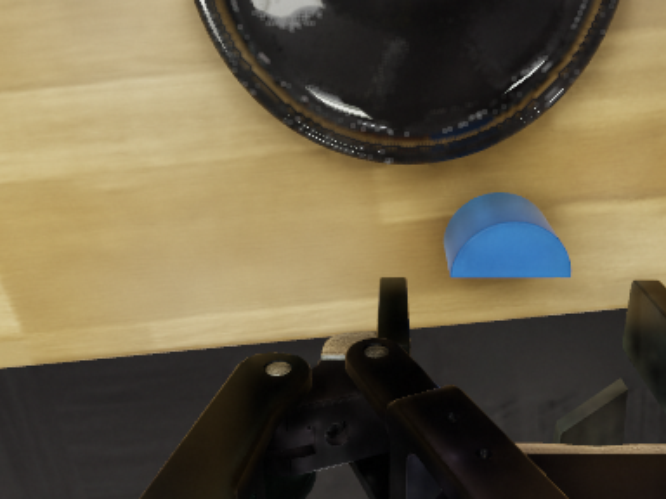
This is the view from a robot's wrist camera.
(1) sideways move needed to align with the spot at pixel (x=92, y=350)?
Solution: Left 5.6 inches.
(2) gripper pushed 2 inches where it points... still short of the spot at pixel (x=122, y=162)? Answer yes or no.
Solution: No.
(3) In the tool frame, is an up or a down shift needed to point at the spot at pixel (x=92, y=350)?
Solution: Down.
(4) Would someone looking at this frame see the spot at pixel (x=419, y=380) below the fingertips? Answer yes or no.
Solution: Yes.
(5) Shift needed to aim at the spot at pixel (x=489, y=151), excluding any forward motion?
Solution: Left 0.1 inches and up 1.3 inches.
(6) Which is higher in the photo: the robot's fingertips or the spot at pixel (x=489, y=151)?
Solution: The spot at pixel (x=489, y=151).
